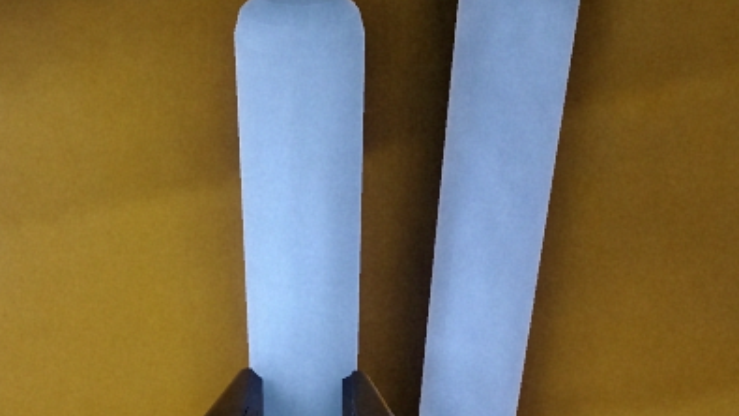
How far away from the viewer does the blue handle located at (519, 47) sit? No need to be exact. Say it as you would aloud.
four inches
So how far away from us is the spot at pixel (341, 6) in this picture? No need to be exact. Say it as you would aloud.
three inches
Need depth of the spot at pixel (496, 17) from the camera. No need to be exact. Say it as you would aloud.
four inches
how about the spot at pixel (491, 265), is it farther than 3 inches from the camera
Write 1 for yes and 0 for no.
1
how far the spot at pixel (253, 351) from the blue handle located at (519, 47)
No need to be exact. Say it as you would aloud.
two inches
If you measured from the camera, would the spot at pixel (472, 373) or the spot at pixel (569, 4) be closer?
the spot at pixel (569, 4)
